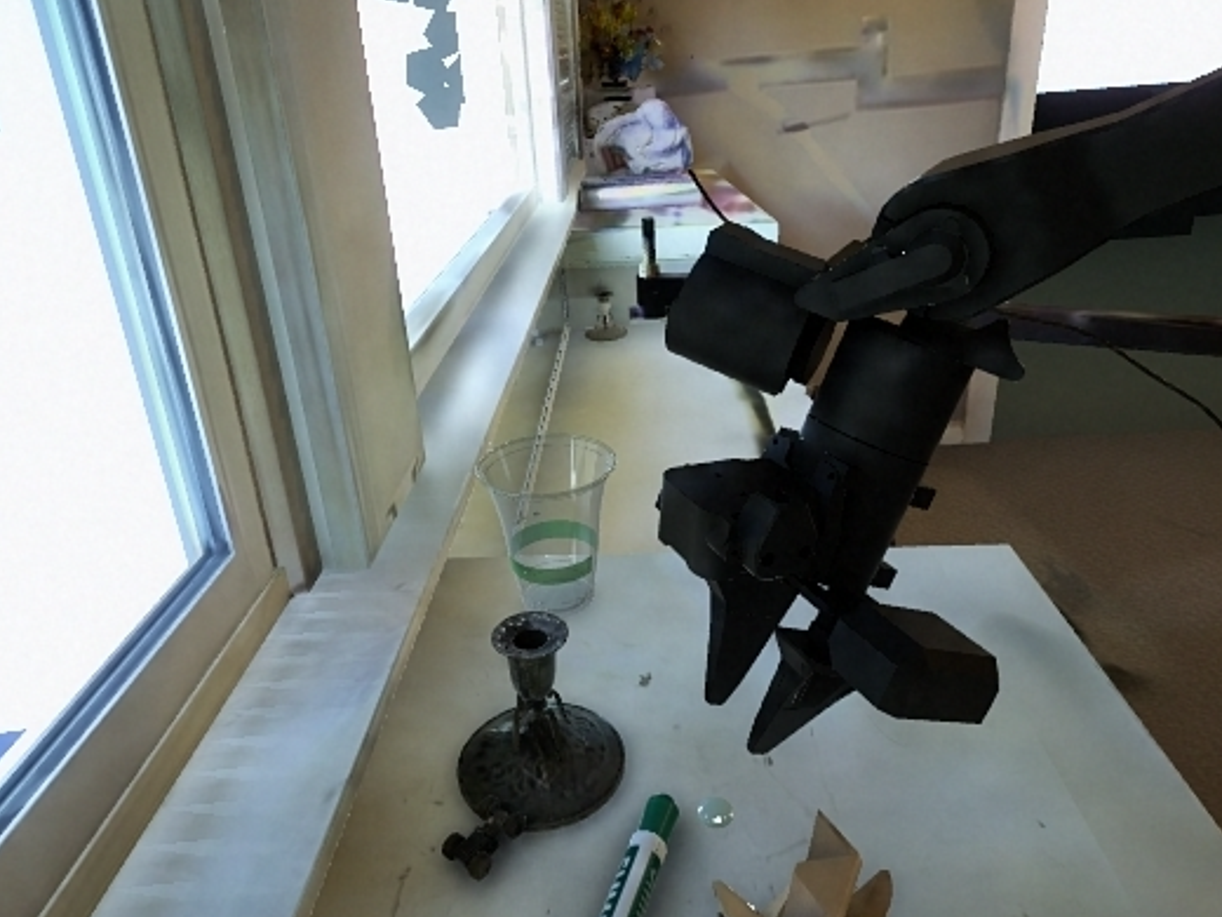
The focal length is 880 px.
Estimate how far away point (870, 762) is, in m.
0.48
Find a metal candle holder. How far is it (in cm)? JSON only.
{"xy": [583, 751], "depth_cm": 48.1}
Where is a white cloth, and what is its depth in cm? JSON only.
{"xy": [661, 149], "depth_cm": 206.1}
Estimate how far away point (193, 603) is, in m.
0.43
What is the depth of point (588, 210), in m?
2.07
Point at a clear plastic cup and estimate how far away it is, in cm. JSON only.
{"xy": [565, 553], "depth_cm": 58.9}
